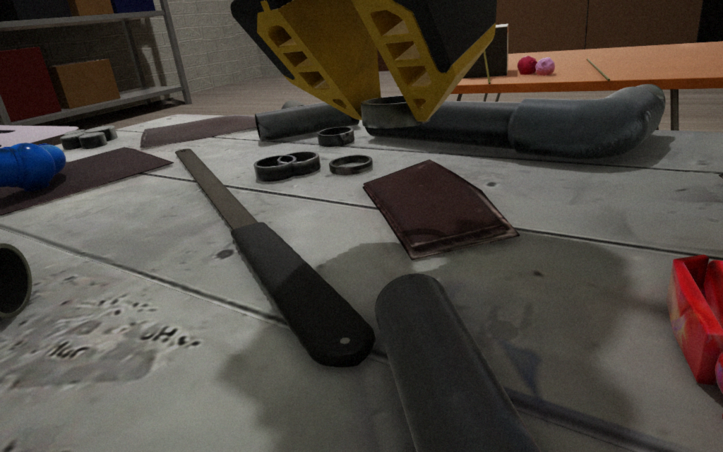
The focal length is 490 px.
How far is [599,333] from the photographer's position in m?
0.145

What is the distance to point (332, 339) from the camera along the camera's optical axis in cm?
14.8

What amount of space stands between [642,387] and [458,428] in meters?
0.063

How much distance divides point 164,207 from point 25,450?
18.2 centimetres

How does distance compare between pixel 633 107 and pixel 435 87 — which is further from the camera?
pixel 633 107

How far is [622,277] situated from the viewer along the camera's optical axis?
17.1 cm

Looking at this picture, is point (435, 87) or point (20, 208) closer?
point (435, 87)

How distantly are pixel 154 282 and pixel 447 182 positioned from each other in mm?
151

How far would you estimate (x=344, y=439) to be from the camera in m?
0.119

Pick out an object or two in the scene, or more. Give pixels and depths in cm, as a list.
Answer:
- small brown sandpaper (435, 220): 22.1 cm
- dark gray pipe (414, 342): 11.7 cm
- long brown sheet (87, 171): 38.9 cm
- brown sandpaper sheet (218, 122): 52.7 cm

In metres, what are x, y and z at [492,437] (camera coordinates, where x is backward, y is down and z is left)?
(-0.087, 0.038, -0.023)

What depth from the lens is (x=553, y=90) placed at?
77.8 cm

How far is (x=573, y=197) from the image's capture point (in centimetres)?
24.1

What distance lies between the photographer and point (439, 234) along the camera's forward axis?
207mm

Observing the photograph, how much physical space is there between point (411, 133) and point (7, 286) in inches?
10.14

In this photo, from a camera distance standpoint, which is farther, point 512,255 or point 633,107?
point 633,107

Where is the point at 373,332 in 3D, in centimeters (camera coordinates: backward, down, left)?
(-15.1, 3.3, -0.4)

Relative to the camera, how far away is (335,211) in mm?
258
